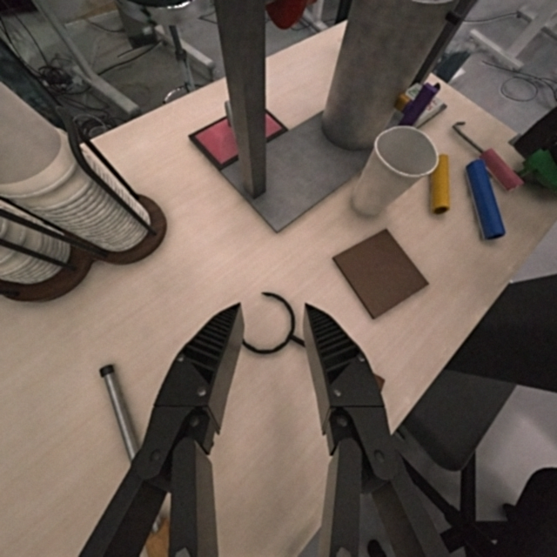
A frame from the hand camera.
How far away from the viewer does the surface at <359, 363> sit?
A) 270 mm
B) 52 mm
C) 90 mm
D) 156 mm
C
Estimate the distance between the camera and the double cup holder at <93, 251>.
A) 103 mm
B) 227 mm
B
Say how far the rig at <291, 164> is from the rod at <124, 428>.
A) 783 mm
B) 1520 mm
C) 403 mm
C
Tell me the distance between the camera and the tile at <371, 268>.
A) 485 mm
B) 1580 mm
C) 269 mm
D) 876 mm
C
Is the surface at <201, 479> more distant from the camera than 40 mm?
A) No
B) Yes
B
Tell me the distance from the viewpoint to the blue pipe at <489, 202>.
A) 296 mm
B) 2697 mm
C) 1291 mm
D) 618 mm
A
